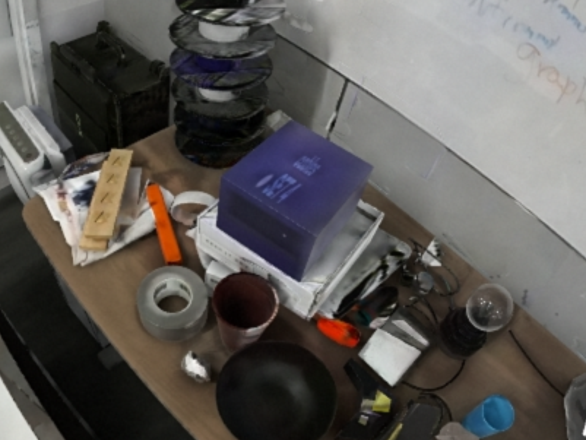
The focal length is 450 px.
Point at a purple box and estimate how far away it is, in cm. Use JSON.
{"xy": [276, 198], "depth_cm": 58.4}
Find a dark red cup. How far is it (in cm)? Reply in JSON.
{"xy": [234, 312], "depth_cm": 69.9}
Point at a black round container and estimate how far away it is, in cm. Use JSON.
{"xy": [295, 407], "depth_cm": 66.0}
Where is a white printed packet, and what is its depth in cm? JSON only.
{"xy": [133, 222], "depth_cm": 79.0}
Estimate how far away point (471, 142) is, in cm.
80.5
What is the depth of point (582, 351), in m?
0.844
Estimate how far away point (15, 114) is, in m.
1.280
